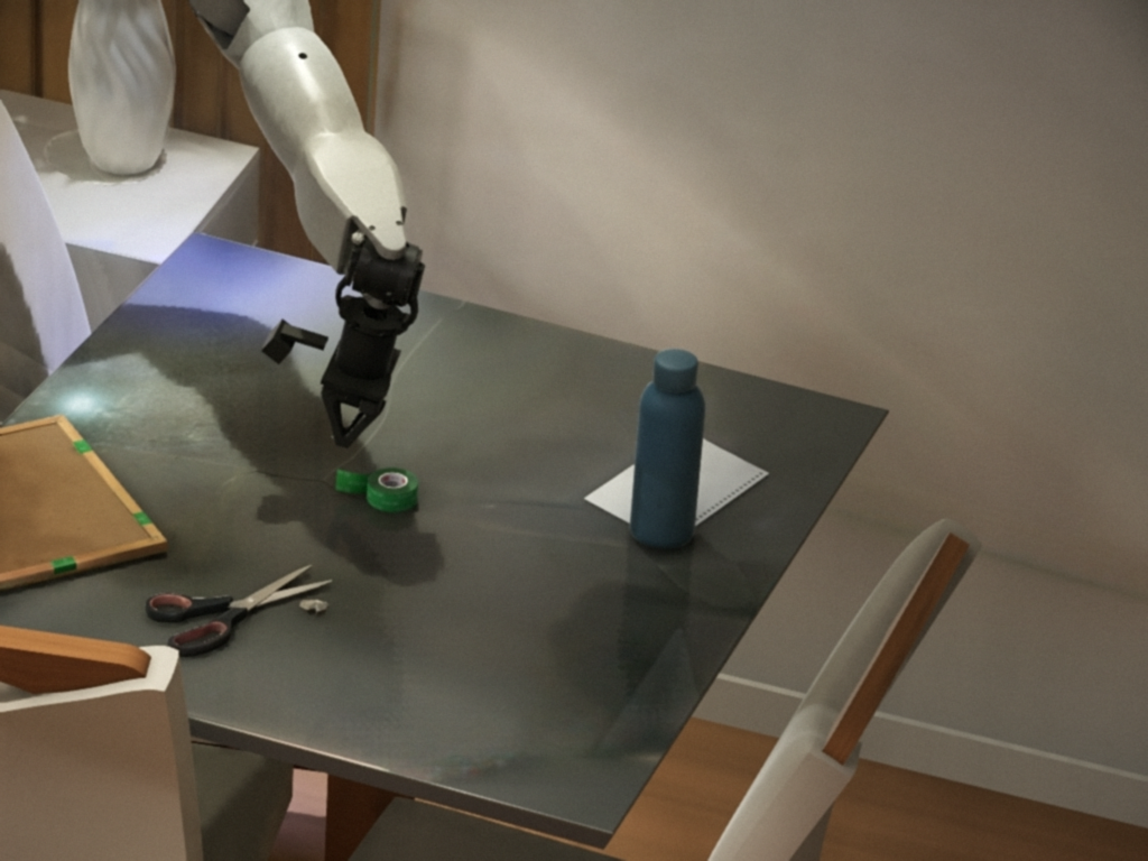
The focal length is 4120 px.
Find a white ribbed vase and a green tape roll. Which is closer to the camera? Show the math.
White ribbed vase: at (133, 82), depth: about 500.4 cm
Green tape roll: at (395, 491), depth: about 435.7 cm
Depths: 435.7 < 500.4
Closer: green tape roll
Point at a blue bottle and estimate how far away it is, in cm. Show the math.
Pixel: (668, 414)
Edges: (634, 462), (700, 468)
Size in the image = sqrt((700 - 634)^2 + (468 - 462)^2) = 66 px
Real size: about 6.9 cm
Depth = focal length * real size / size in the image = 4120 * 6.9 / 66 = 430.7 cm
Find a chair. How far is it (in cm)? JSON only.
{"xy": [811, 789], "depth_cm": 376.8}
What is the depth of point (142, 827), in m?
4.005
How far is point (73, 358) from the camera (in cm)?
459.8
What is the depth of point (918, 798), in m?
5.345
